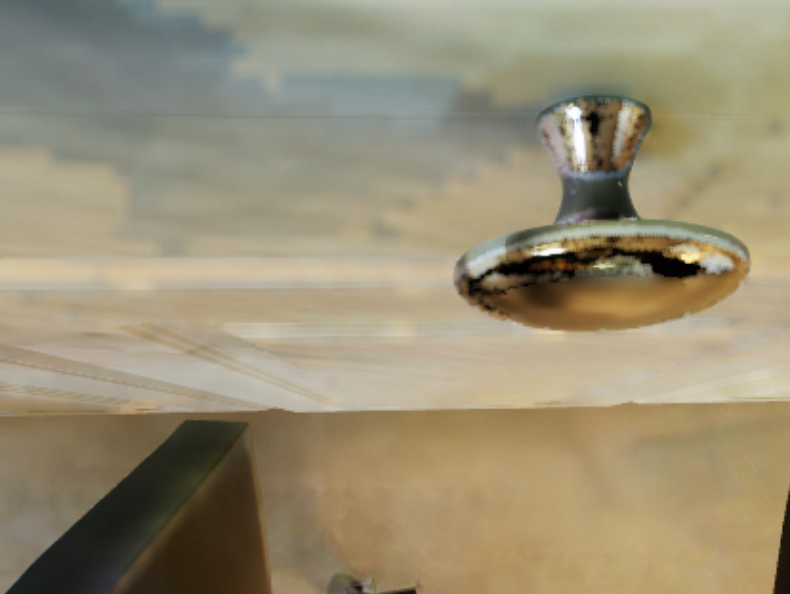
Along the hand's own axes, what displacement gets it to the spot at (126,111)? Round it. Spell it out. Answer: Left: four centimetres / up: four centimetres / forward: one centimetre
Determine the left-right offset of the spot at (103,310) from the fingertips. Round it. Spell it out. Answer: Left: ten centimetres
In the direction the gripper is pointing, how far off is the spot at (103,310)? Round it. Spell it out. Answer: Eleven centimetres
